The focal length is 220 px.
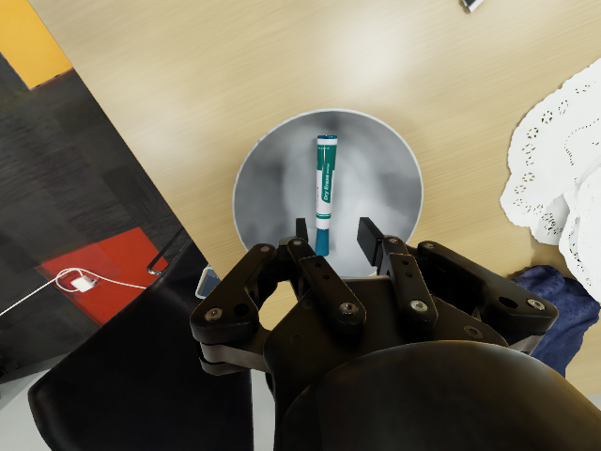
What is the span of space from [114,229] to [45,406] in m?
0.912

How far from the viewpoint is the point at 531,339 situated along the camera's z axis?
0.270ft

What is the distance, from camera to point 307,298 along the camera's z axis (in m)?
0.090

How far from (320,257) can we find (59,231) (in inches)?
60.07

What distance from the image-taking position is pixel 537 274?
299mm

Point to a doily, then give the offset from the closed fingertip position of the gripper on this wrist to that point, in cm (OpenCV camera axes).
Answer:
(571, 263), offset (31.6, 4.6, 9.7)

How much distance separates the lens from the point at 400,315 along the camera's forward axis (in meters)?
0.078

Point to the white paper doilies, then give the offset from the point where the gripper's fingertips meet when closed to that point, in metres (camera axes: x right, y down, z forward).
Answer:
[549,153], offset (0.254, -0.082, 0.067)

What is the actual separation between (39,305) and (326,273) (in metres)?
1.967

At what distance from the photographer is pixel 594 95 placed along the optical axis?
0.715ft

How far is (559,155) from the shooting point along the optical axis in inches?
9.56

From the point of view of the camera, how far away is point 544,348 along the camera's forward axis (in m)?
0.299

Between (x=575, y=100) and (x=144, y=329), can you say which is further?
(x=144, y=329)

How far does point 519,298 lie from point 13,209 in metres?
1.690

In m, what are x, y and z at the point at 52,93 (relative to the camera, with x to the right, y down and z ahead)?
(-0.938, -0.498, 0.815)

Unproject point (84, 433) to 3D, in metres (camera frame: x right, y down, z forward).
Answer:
(-0.391, 0.376, 0.390)

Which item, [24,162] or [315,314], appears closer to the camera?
[315,314]

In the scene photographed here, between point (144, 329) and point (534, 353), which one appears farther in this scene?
point (144, 329)

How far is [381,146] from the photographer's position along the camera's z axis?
7.96 inches

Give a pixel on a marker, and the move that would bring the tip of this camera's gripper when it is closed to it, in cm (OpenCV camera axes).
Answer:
[323, 223], offset (0.0, -0.4, 6.0)
